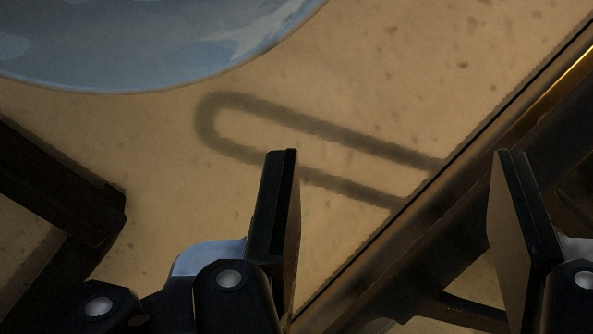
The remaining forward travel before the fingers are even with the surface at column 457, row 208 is 0.125 meters.
